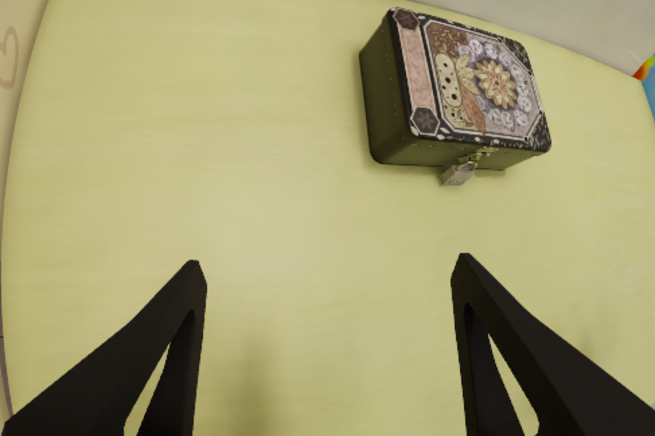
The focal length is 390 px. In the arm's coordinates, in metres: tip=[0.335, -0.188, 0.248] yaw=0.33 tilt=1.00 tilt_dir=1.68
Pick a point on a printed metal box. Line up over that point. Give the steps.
Printed metal box: at (437, 88)
Spot straight below the gripper: (250, 282)
Error right in the image ≈ 0.133 m
Error up in the image ≈ 0.150 m
Image right, in the arm's axes = (cos(yaw), sin(yaw)) = (cos(0.33), sin(0.33)) = (0.946, 0.324)
Image up, in the arm's axes = (-sin(yaw), cos(yaw)) = (-0.324, 0.946)
Move = error right × image right + error up × image up = 0.133 × (0.946, 0.324) + 0.150 × (-0.324, 0.946) = (0.077, 0.185) m
Goal = tip + move = (0.335, -0.188) + (0.077, 0.185) = (0.412, -0.003) m
Distance to move = √(0.077² + 0.185²) = 0.200 m
Lined up before the move (within 0.02 m)? 0.200 ≥ 0.02, so no
